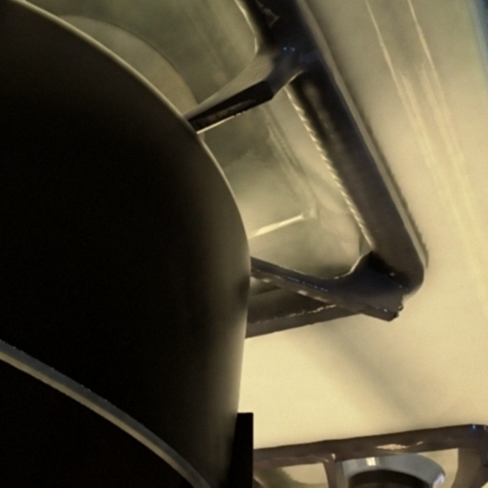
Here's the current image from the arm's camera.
The distance separating the burner grate at pixel (265,9) from the fingertips is 4.9 inches.
